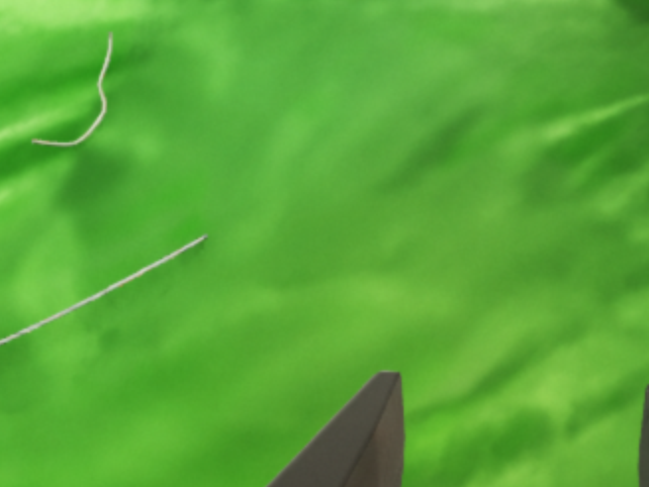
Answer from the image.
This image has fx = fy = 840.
(1) Measure the point at (222,175) to the point at (620,390), straight line. Measure in cm. A rough figure will do. Return JSON.
Solution: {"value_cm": 14}
(2) What's the 3D distance the point at (163,343) to the point at (582,123), in cm? A rough figure will do. Return JSON.
Solution: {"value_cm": 14}
(3) How far does the point at (163,343) lie from the point of view of this shot, in cm? A rough figure will do. Return JSON.
Solution: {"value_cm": 26}
(4) how far is it the point at (179,454) to the point at (378,270)
Measure in cm. A rough figure will do. Return JSON.
Solution: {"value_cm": 7}
(5) Camera-wise, the point at (281,101) or the point at (620,390), which is closer? Return JSON.
Solution: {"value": "point at (620,390)"}
